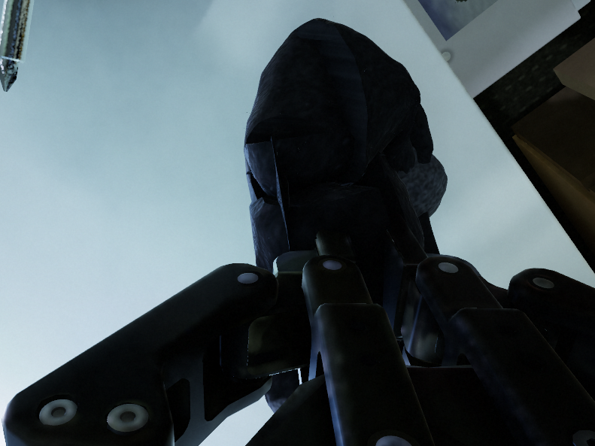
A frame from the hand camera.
<question>Which one is closer to the lens, the surface at (487, 307) or the surface at (393, 114), in this image? Tell me briefly.</question>
<answer>Going with the surface at (487, 307).</answer>
<question>What's the camera's distance to the surface at (426, 137)? Answer in centimeters. Tell me briefly.</question>
<answer>Depth: 18.4cm.</answer>
<question>Between the surface at (426, 137) and the surface at (117, 338), how far is it? Answer in centimeters. Tell me briefly.</question>
<answer>About 11.9cm apart.</answer>
<question>camera to the surface at (322, 428) distance pls
Answer in centimeters. Tell me briefly.</question>
<answer>Around 8.5cm.</answer>
<question>Distance of the surface at (338, 374) from camera < 10cm?</question>
<answer>yes</answer>
